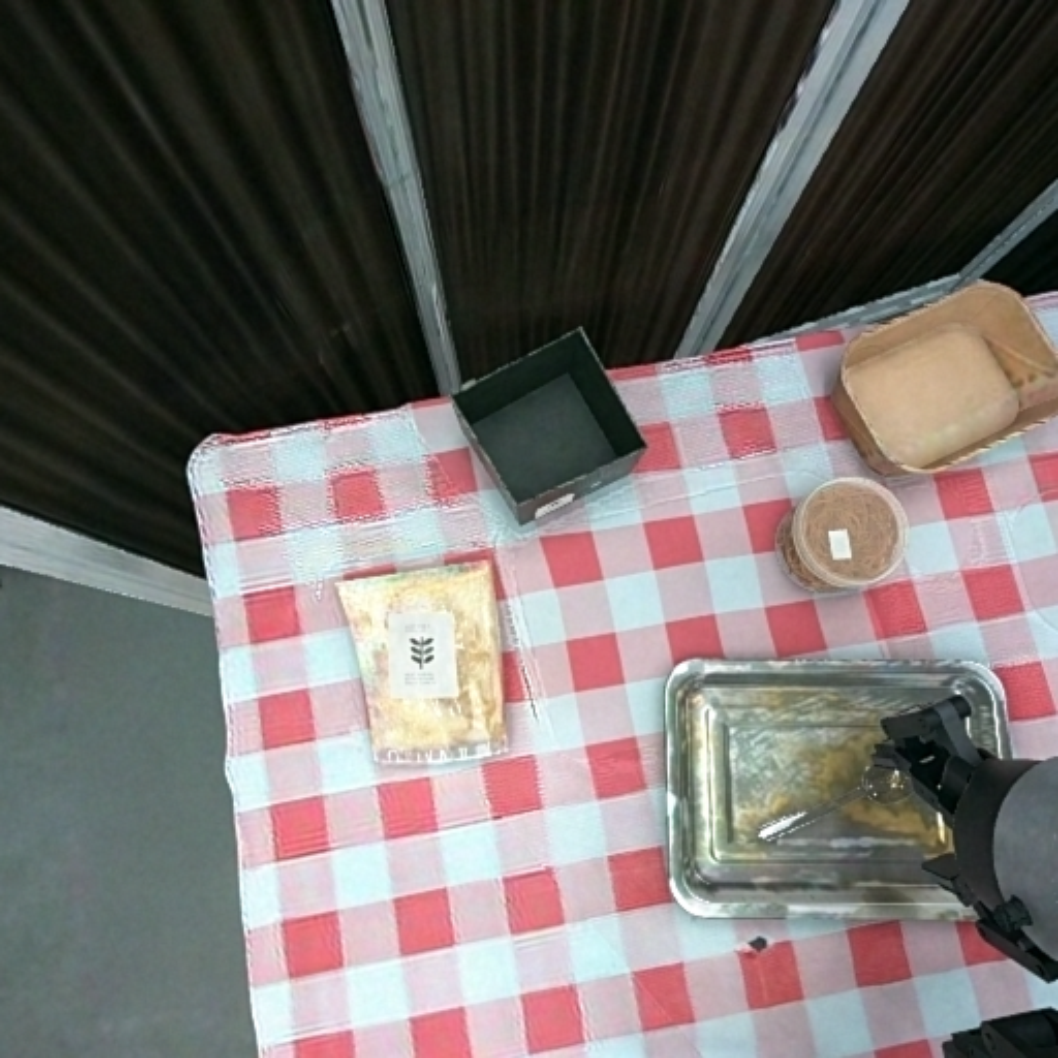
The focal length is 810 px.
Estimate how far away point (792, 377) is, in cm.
68.7
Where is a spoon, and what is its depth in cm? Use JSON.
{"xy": [881, 786], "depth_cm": 61.8}
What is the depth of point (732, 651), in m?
0.640
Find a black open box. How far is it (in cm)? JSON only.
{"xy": [581, 424], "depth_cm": 67.6}
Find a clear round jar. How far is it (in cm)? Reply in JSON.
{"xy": [796, 575], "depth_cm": 63.2}
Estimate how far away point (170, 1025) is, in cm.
119.2
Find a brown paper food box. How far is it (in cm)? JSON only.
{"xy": [999, 360], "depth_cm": 68.3}
